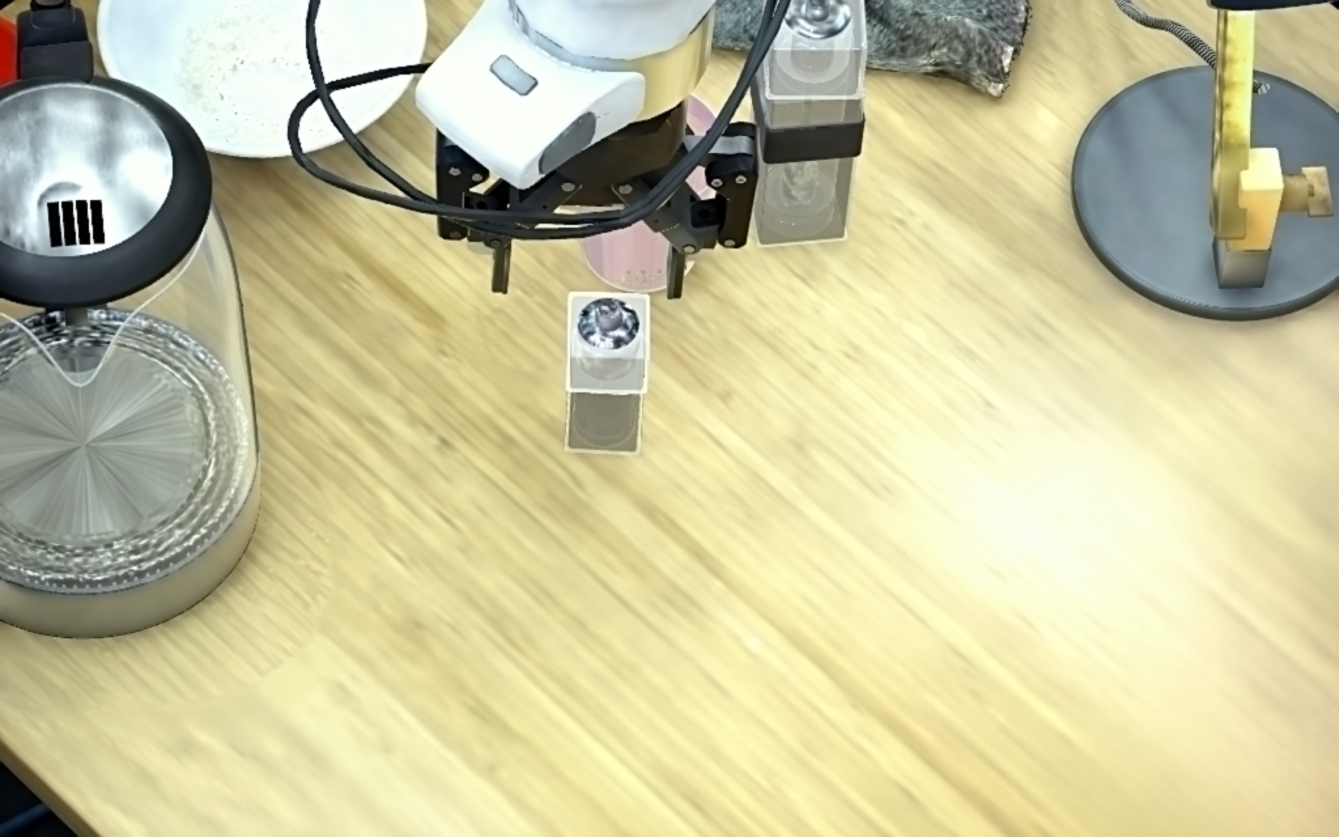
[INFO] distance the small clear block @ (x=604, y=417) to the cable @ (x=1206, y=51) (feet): 1.1
